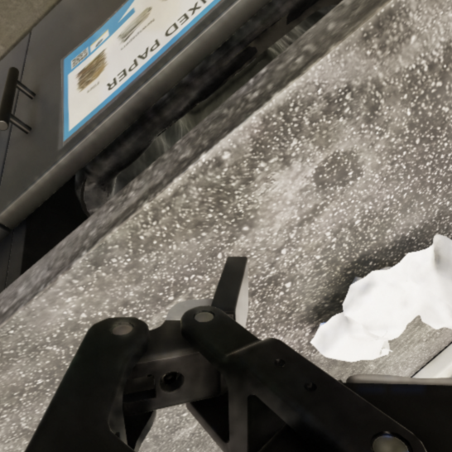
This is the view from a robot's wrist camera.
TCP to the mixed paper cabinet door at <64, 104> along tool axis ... 34.8 centimetres
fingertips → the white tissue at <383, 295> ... 17.8 centimetres
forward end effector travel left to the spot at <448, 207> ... 19.3 centimetres
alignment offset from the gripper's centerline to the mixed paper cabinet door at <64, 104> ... 27.2 centimetres left and 2.7 centimetres up
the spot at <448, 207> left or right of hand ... right
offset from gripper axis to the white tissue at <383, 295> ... 4.3 centimetres right and 9.1 centimetres down
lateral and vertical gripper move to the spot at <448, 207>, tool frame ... 9.9 centimetres right and 3.7 centimetres down
